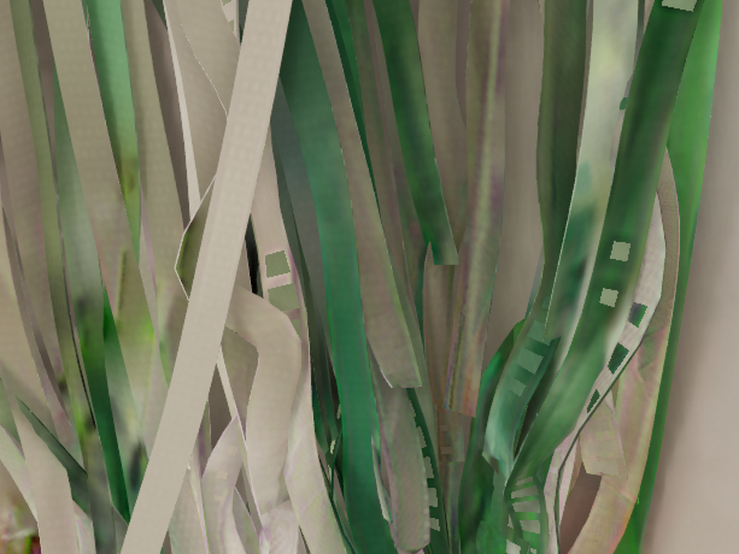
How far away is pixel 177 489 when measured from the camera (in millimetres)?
234

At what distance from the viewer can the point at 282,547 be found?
0.255 metres

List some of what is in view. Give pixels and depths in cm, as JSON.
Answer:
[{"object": "white strip", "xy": [241, 171], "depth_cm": 21.9}]

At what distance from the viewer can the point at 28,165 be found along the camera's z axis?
0.856 ft

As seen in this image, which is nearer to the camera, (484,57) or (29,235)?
(484,57)

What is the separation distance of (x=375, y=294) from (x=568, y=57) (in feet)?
0.229

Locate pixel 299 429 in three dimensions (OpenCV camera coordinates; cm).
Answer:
(-1.7, 3.7, 23.9)

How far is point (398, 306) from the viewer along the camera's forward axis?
0.774 ft

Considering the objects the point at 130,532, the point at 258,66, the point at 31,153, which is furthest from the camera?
the point at 31,153

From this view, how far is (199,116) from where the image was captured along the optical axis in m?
0.234

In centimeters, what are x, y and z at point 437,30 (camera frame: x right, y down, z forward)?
(1.6, -6.0, 24.5)

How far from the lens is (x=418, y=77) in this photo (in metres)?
0.240

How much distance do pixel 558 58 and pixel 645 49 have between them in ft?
0.064

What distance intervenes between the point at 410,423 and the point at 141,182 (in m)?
0.091

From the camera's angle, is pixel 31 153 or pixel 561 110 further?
pixel 31 153

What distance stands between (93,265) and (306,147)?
76 mm

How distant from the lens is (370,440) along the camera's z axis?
0.241m

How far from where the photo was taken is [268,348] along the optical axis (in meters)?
0.229
